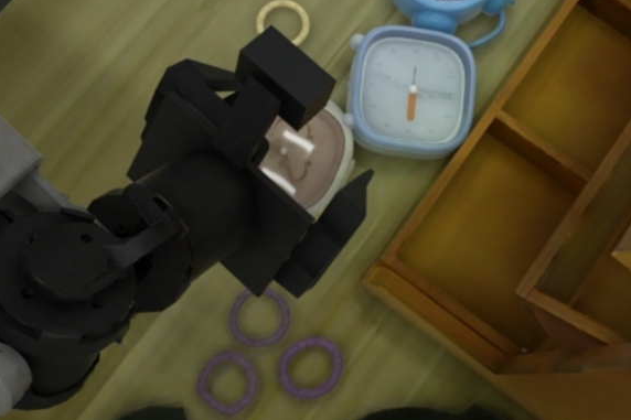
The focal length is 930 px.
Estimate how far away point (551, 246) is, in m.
0.467
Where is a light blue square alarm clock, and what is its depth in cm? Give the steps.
Location: (425, 98)
Edges: (403, 157), (416, 27)
Span in the image = √((416 − 403)² + (157 − 27)²) = 131 px
Real span ≈ 9.4 cm
Distance = focal length × real span / span in the image = 930 × 9.4 / 131 = 66.7 cm
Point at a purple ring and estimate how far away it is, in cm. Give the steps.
Location: (220, 407)
Edges: (206, 404), (250, 361)
Span in the image = √((250 − 206)² + (404 − 361)²) = 62 px
Real span ≈ 4.0 cm
Distance = focal length × real span / span in the image = 930 × 4.0 / 62 = 60.0 cm
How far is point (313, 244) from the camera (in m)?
0.503
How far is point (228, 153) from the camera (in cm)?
46.0
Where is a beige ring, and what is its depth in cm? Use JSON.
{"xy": [305, 14], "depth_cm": 70.6}
